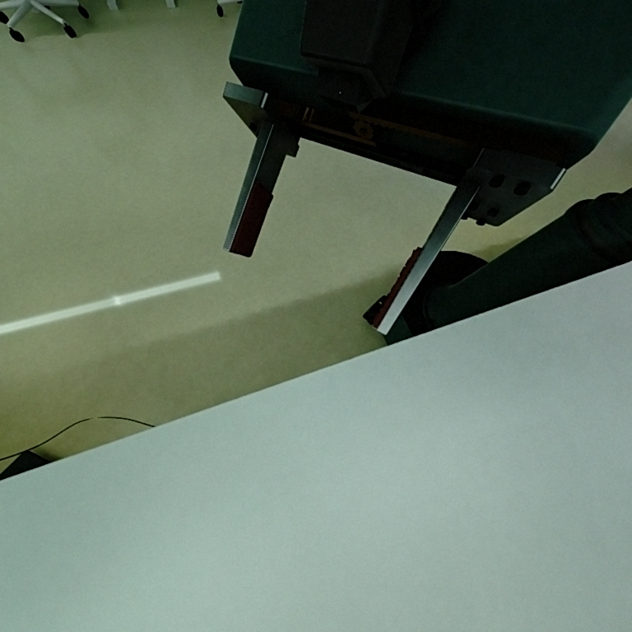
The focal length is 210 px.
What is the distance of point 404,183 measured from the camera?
4.426 feet

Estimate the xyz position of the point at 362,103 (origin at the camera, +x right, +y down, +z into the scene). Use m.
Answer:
(0.015, -0.068, 0.067)

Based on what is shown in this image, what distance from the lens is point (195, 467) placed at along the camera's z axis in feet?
0.46

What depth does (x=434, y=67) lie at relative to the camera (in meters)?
0.07

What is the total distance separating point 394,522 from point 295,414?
0.306ft

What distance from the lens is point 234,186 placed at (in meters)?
1.25

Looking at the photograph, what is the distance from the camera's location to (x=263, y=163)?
0.11 metres

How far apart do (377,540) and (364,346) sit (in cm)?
84.4

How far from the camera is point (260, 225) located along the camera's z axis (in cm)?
12.7

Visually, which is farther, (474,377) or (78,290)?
(78,290)

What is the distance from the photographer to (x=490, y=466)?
0.493 ft

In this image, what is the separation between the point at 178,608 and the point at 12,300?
1.54m

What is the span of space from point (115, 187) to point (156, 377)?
1.16 meters

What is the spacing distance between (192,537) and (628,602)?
0.27 metres

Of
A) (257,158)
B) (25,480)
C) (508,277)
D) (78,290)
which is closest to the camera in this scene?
(257,158)

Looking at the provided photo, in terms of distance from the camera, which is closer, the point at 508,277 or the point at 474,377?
the point at 474,377

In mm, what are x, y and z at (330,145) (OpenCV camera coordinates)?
(8, -96, 116)

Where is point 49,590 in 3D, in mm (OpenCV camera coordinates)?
(-149, 154, 116)

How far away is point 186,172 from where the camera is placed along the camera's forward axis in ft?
4.15

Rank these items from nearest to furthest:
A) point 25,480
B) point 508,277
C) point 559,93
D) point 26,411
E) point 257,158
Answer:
1. point 559,93
2. point 257,158
3. point 25,480
4. point 508,277
5. point 26,411

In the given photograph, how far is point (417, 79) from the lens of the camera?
7.2 centimetres

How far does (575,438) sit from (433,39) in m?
0.26

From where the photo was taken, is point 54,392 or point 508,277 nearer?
point 508,277
